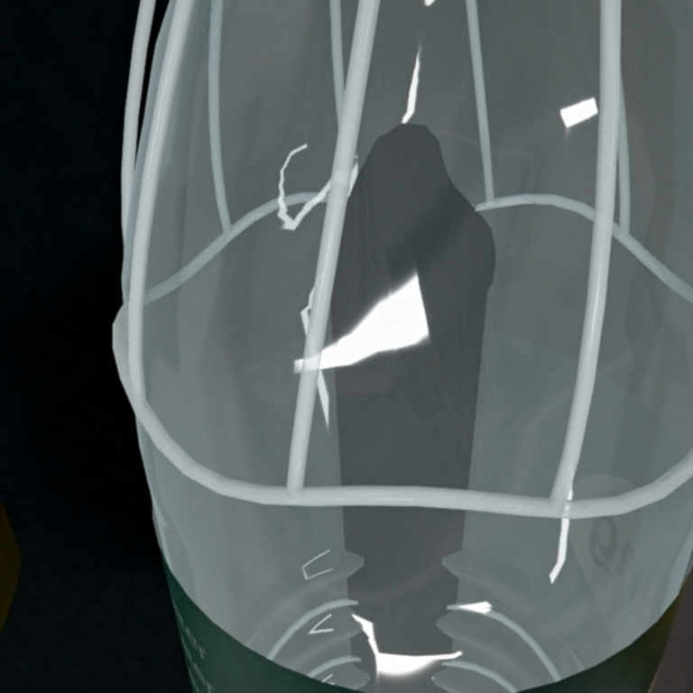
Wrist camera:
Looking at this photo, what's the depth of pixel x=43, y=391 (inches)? Close to 4.7 inches.
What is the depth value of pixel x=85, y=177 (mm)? Around 99 millimetres.
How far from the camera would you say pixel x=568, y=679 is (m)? Pixel x=568, y=679 sits about 0.063 metres away.
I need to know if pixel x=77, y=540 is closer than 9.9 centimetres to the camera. no
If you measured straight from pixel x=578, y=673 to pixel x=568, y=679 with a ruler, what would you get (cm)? It comes to 0.1 centimetres.
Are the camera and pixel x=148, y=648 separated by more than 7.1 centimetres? yes
